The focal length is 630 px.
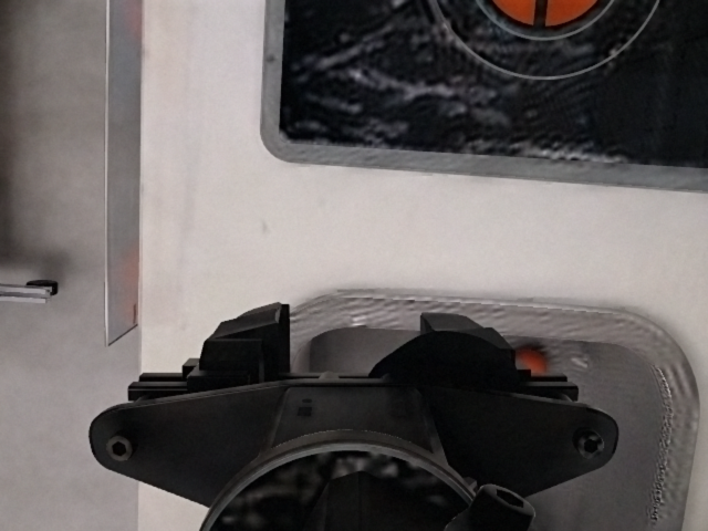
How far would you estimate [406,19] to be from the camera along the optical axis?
0.233 metres

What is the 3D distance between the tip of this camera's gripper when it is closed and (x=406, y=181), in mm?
85

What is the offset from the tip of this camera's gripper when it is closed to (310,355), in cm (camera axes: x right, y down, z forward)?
(-2.2, 2.0, 12.4)

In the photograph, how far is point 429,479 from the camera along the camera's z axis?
0.253 feet

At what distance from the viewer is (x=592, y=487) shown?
31.3 centimetres

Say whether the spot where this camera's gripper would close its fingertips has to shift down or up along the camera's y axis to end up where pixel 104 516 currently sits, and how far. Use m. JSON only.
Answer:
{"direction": "down", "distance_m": 0.369}

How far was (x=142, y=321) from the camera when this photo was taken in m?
0.252

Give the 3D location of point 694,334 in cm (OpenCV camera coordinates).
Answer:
(13.9, 2.8, 25.7)

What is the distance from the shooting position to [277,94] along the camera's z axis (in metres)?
0.236

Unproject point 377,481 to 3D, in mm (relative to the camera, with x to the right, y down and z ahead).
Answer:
(3, 26, 74)

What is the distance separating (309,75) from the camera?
23.6 centimetres

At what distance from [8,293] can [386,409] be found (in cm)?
89.7

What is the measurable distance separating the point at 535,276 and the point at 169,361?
0.152 meters

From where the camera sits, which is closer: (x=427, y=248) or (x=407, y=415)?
(x=407, y=415)

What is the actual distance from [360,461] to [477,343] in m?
0.059

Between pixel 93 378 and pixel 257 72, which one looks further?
pixel 93 378

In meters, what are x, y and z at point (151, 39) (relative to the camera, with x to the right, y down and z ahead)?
(-0.077, -0.085, 0.237)

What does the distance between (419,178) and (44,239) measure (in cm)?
83.1

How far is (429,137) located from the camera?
0.786 feet

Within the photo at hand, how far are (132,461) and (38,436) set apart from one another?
0.977m

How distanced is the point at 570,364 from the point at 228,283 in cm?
18.3

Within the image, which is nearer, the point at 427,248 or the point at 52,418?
the point at 427,248

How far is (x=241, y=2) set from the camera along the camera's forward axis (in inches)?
9.27

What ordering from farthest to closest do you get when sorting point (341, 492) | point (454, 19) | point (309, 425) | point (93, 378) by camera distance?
point (93, 378), point (454, 19), point (309, 425), point (341, 492)

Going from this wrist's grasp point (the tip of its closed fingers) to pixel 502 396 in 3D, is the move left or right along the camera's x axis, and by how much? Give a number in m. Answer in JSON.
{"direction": "right", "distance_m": 0.028}

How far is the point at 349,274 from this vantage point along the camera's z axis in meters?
0.251

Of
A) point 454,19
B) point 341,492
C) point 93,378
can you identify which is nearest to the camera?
point 341,492
